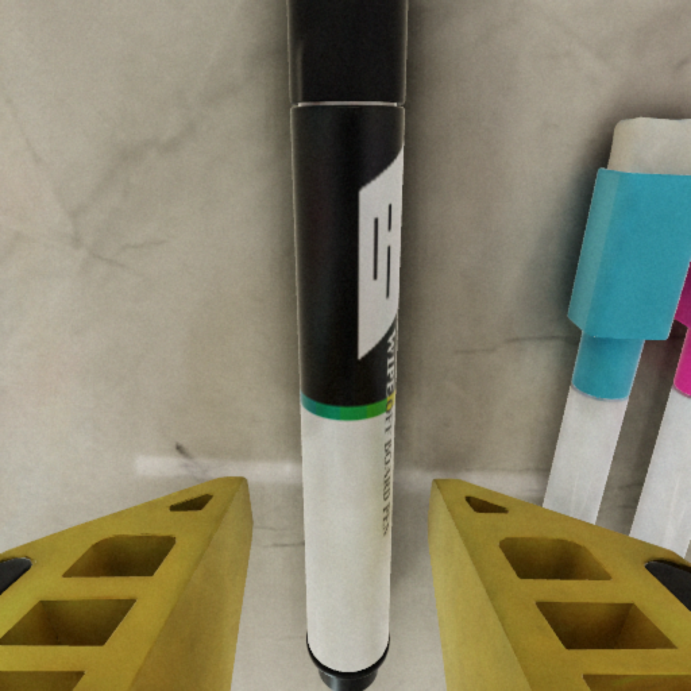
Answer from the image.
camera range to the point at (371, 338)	3 inches
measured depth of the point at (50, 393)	4 inches
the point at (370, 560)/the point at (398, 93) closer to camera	the point at (398, 93)
